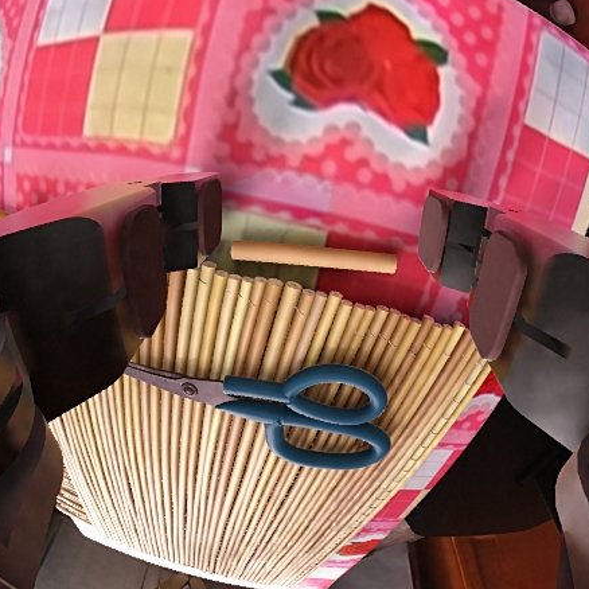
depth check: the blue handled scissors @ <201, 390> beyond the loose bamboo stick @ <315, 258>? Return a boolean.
True

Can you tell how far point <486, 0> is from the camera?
10.1 cm

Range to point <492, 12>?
10.4 cm

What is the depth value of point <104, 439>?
23.2 cm

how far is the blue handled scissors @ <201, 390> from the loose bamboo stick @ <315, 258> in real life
10.2 cm

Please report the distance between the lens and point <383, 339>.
17.0 cm

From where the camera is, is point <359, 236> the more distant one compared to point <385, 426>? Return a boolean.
False

